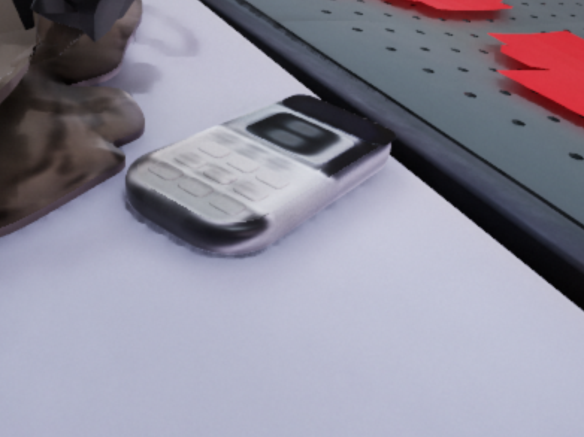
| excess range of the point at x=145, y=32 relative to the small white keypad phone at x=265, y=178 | 4.7 in |
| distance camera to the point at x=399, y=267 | 6.4 in |
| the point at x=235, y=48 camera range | 11.5 in |
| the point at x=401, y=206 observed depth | 7.5 in |
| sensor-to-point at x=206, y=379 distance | 4.8 in |
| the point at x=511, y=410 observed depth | 5.0 in |
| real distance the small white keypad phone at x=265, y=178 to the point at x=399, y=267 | 1.8 in |
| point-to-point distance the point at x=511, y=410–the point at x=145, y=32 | 9.4 in |
